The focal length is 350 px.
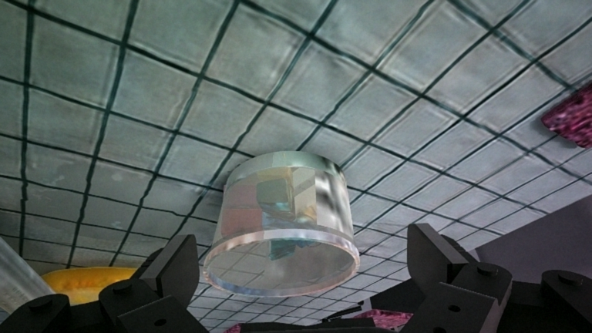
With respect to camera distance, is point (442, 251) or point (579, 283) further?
point (442, 251)

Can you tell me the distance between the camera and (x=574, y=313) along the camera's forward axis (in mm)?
80

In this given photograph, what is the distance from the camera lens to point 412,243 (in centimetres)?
13.7

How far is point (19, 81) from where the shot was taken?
183 millimetres

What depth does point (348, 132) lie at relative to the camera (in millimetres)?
231

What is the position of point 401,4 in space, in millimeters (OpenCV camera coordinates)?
(49, -75, 163)

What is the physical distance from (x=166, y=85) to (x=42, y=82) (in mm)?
63

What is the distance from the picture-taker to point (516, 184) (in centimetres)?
29.4

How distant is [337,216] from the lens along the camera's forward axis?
21.9 centimetres

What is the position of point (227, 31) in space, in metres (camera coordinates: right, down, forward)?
(-0.033, -0.064, 0.168)

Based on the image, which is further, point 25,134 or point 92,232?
point 92,232

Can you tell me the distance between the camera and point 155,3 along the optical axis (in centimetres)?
15.5

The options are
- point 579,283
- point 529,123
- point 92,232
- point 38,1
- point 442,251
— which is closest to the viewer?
point 579,283

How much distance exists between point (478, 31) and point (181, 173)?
202mm

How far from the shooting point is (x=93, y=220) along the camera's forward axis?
0.970 ft

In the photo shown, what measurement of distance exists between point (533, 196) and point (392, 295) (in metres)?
0.440

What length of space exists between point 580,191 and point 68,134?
401 millimetres

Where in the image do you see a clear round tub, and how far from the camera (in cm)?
(286, 190), 21.6 cm
